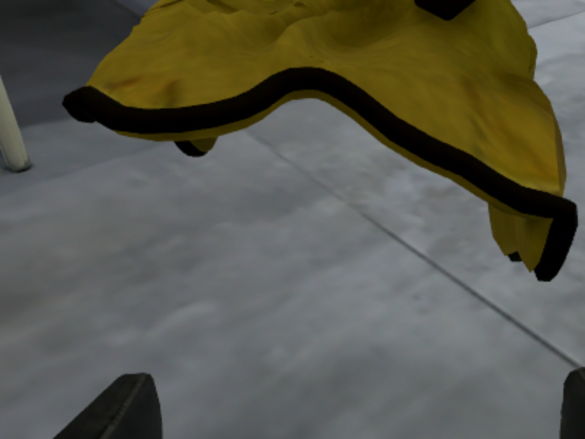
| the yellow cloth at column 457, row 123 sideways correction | right by 27 mm |
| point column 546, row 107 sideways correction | right by 57 mm |
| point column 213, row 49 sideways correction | left by 39 mm |
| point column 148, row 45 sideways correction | left by 58 mm |
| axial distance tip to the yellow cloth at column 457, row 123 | 81 mm |
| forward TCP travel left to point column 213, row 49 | 110 mm |
